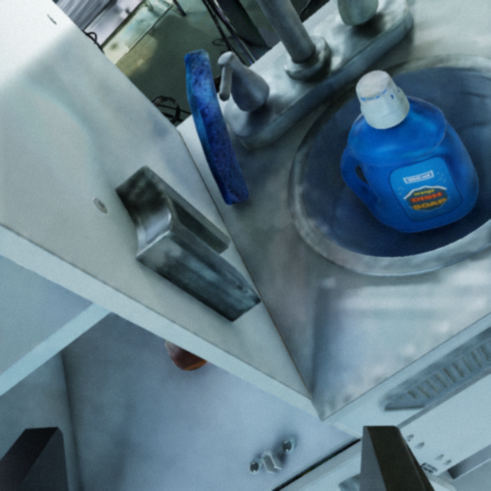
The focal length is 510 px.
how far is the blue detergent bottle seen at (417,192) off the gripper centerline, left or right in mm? Right 115 millimetres
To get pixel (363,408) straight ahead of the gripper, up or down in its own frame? Down
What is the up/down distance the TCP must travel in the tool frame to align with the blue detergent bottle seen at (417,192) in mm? Up 6 millimetres
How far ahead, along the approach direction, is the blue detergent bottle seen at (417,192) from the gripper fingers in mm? 239 millimetres
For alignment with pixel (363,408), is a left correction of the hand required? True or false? False
